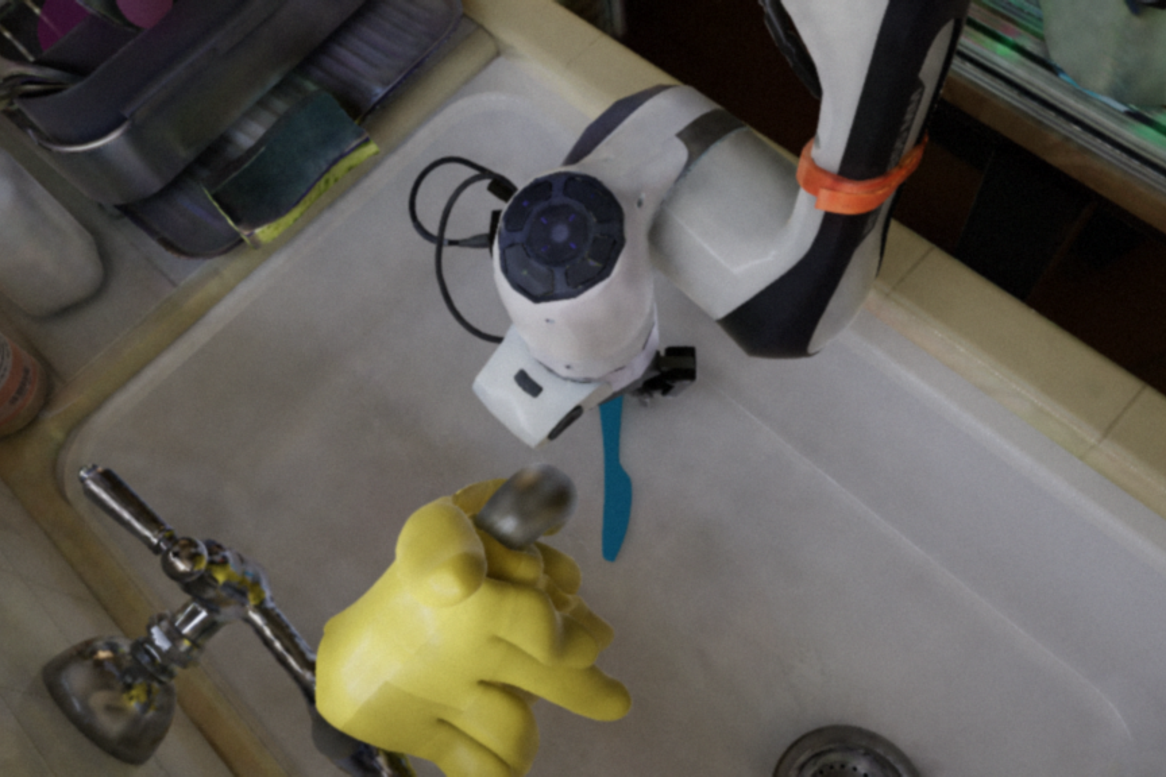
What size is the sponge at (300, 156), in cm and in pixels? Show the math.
Actual size: about 11.3 cm
Endpoints: (226, 217), (349, 118)
Size in pixels = sqrt((349 - 226)^2 + (217 - 118)^2) = 158 px
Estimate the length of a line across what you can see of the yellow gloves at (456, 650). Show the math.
Actual size: about 11.0 cm
Endpoints: (330, 723), (549, 597)
Size in pixels = sqrt((549 - 330)^2 + (723 - 597)^2) = 253 px
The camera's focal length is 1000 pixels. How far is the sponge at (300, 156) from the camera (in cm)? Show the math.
Distance = focal length * actual size / size in pixels = 1000 * 11.3 / 158 = 71.5 cm
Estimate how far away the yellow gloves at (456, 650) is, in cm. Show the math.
Distance = focal length * actual size / size in pixels = 1000 * 11.0 / 253 = 43.5 cm
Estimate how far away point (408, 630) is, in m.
0.43
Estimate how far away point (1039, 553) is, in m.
0.69
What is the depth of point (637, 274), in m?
0.54
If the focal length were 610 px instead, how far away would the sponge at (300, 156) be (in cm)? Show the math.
Distance = focal length * actual size / size in pixels = 610 * 11.3 / 158 = 43.6 cm
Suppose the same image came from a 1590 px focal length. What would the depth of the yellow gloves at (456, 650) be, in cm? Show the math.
Distance = focal length * actual size / size in pixels = 1590 * 11.0 / 253 = 69.1 cm
